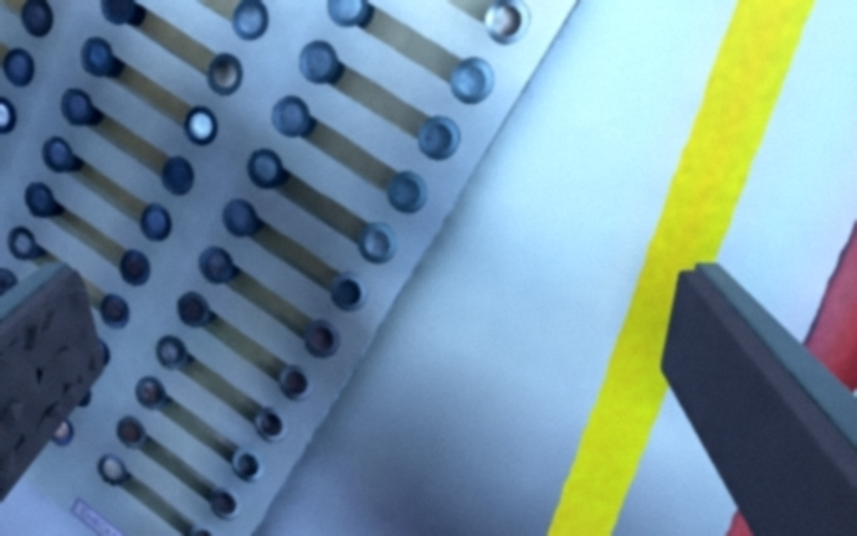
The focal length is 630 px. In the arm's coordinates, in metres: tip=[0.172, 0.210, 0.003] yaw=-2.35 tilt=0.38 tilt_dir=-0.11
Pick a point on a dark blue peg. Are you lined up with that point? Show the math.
Dark blue peg: pixel (22, 61)
Where the gripper would land: (460, 260)
Error right in the picture ≈ -0.127 m
Error up in the picture ≈ 0.055 m
Picture right, in the arm's axes = (cos(yaw), sin(yaw)) = (cos(-2.35), sin(-2.35)) = (-0.703, -0.711)
Picture up, in the arm's axes = (-sin(yaw), cos(yaw)) = (0.711, -0.703)
Move = error right × picture right + error up × picture up = -0.127 × (-0.703, -0.711) + 0.055 × (0.711, -0.703) = (0.128, 0.052) m
Goal = tip + move = (0.172, 0.210) + (0.128, 0.052) = (0.300, 0.262) m
Length of the move = √(0.128² + 0.052²) = 0.138 m
Lined up (within 0.02 m)? 0.138 ≥ 0.02, so no
